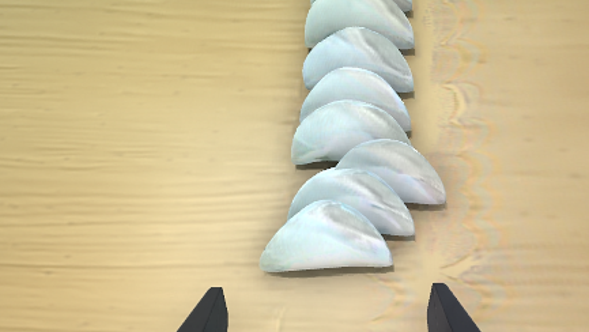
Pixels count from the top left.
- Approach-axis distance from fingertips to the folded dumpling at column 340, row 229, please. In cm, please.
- about 3.5 centimetres
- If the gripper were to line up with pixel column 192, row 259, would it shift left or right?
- left
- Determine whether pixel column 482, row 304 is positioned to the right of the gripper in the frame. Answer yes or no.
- yes
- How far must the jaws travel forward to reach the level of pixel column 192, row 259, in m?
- about 0.041 metres
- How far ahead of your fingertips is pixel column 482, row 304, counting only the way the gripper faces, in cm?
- about 2.4 centimetres
